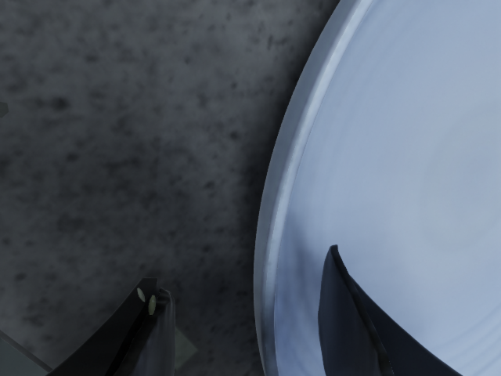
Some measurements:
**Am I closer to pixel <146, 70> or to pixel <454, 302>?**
Pixel <146, 70>.

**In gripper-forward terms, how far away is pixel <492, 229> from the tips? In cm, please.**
7.8 cm.

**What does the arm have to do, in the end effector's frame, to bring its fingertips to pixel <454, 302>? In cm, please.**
Right by 8.6 cm / down by 4.9 cm / forward by 7.0 cm.

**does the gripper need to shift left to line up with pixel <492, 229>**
No.

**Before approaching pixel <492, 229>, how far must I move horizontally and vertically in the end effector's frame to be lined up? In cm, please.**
Right by 10.1 cm / down by 2.0 cm.

